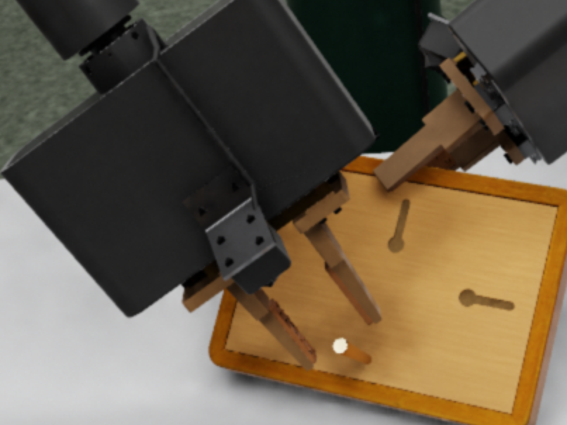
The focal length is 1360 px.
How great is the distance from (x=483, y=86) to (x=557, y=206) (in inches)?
2.88

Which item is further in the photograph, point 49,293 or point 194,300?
point 49,293

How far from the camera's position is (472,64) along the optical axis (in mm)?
670

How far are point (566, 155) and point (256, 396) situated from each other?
0.830ft

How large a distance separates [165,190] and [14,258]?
242 millimetres

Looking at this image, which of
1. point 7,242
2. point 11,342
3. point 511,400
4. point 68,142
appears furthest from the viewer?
point 7,242

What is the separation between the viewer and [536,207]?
0.657 metres

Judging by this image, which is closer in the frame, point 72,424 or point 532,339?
point 532,339

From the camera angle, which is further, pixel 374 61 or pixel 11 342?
pixel 374 61

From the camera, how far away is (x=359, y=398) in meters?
0.665

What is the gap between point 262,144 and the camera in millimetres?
592

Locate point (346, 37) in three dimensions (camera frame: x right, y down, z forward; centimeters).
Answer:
(5.1, -14.2, 110.3)

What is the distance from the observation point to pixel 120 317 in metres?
0.758

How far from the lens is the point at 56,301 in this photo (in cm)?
77.6

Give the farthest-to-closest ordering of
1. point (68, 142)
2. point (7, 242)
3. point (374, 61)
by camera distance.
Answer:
point (374, 61)
point (7, 242)
point (68, 142)

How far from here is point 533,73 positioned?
626 mm

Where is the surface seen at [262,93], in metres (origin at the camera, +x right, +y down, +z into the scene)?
(-0.009, -0.051, 0.586)

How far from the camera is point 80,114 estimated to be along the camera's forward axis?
587 mm

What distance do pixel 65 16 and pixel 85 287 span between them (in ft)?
0.785

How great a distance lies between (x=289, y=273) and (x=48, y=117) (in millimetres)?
1372

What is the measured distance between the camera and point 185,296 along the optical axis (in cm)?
62.4

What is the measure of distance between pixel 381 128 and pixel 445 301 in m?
0.510

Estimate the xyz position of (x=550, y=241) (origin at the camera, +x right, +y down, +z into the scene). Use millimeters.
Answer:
(129, 14, 651)
